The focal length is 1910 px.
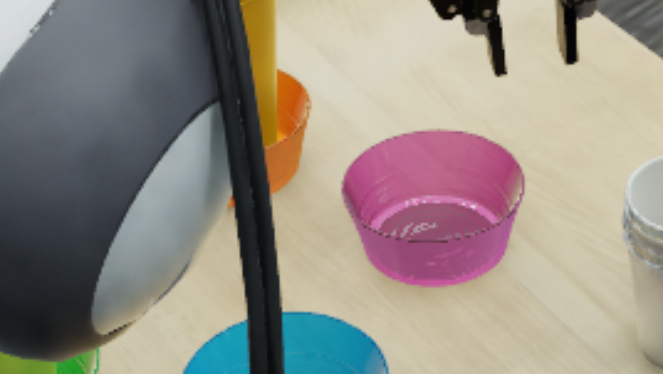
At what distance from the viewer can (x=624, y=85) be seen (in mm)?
1395

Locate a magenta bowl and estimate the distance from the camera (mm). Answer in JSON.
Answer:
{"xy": [429, 204], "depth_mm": 1294}

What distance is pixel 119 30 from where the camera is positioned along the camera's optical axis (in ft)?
1.477

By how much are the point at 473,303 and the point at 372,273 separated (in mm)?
73

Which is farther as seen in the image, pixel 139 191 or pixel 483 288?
pixel 483 288

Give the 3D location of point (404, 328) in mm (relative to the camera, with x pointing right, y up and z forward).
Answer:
(46, -88, 1203)

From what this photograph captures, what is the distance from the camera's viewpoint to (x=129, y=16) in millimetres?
453

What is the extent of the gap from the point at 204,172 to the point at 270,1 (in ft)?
2.603

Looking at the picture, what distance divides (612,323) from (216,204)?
746 millimetres

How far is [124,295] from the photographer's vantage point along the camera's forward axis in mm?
468

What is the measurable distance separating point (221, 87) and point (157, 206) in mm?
33

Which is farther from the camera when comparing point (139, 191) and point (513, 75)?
point (513, 75)

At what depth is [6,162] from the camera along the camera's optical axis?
0.438 metres

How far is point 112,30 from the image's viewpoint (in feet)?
1.474

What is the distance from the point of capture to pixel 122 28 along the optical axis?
451 mm

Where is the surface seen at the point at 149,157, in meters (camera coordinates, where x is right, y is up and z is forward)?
(-0.042, 0.007, 0.448)

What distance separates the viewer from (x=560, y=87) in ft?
4.586
